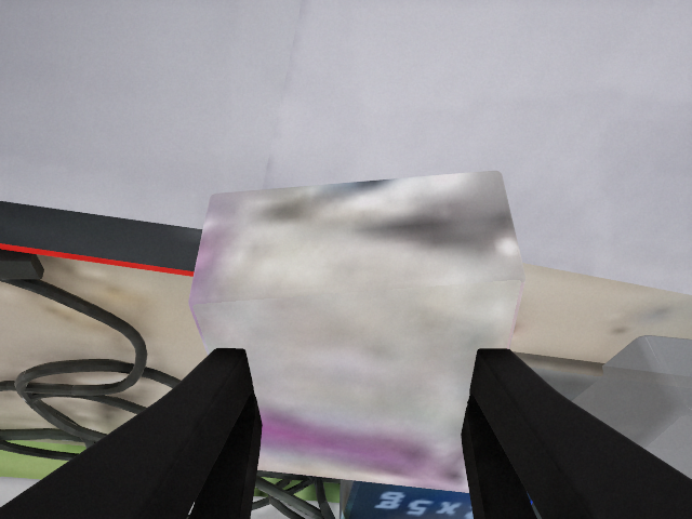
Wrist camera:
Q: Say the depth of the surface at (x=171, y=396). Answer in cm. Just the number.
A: 8
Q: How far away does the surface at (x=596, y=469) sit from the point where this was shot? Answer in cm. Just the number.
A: 6
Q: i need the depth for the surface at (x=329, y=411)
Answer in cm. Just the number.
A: 11
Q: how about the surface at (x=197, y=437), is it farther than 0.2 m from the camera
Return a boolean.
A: false
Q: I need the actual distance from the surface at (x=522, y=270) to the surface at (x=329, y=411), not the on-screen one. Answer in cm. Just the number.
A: 5
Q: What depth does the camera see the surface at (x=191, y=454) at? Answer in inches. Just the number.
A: 3
